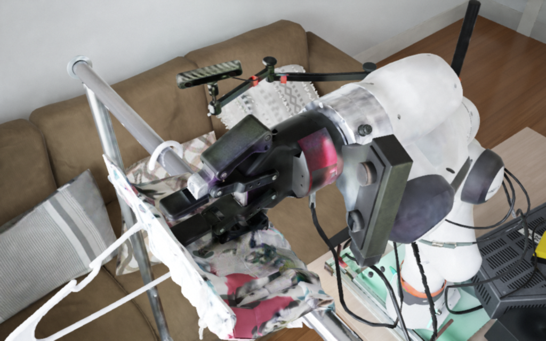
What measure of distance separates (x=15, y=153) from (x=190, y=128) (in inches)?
27.27

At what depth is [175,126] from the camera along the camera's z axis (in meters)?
2.176

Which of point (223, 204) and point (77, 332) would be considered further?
point (77, 332)

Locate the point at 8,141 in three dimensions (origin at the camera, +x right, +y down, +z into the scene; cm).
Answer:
(-93.5, -10.1, 183.6)

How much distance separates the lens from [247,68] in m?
2.280

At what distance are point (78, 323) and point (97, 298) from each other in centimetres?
127.0

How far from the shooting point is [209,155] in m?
0.423

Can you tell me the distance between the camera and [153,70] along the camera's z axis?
2.190 metres

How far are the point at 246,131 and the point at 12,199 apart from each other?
169.9 cm

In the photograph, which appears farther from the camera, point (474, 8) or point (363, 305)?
point (363, 305)

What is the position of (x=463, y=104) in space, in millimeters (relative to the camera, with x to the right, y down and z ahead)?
(295, -102, 806)

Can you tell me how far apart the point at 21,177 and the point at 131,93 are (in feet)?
1.689

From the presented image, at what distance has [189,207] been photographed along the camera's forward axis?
0.420 m

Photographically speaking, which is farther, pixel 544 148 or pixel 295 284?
pixel 544 148

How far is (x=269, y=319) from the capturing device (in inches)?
16.69

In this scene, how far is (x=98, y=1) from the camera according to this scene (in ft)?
7.012

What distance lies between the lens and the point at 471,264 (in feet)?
3.724
